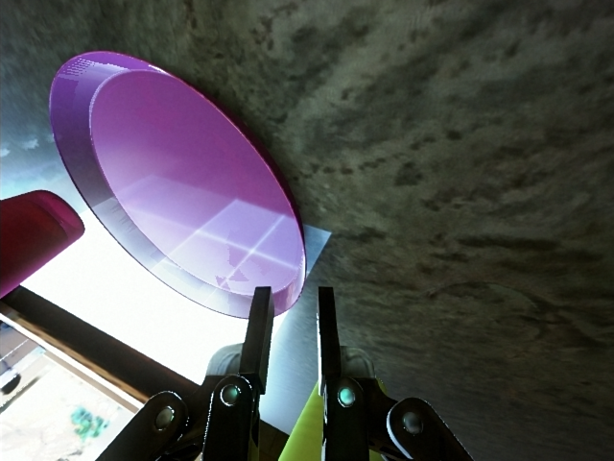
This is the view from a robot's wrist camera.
Find the distance between the purple plate at column 140, row 120 and the camera. Answer in a sentence. From the lens, the purple plate at column 140, row 120 is about 0.148 meters away.
how far away is the spot at pixel column 58, row 312 from the camera in this shot
Answer in a sentence. The scene depth at the spot at pixel column 58, row 312 is 0.601 meters.
How far off is the spot at pixel column 386, row 422 from whoever took this picture? Answer in a sentence. The scene depth at the spot at pixel column 386, row 422 is 0.078 meters.
Please tell me the depth of the spot at pixel column 329, row 447 as seen from the camera. Answer in a sentence. Measured from the camera, the spot at pixel column 329, row 447 is 0.069 meters away.
Tell me the distance between the camera and the spot at pixel column 255, row 410. Answer in a sentence. Relative to the camera, the spot at pixel column 255, row 410 sits at a depth of 0.088 meters.
From this vantage point, how far off is the spot at pixel column 158, row 387? Answer in a sentence. The scene depth at the spot at pixel column 158, row 387 is 0.500 meters.
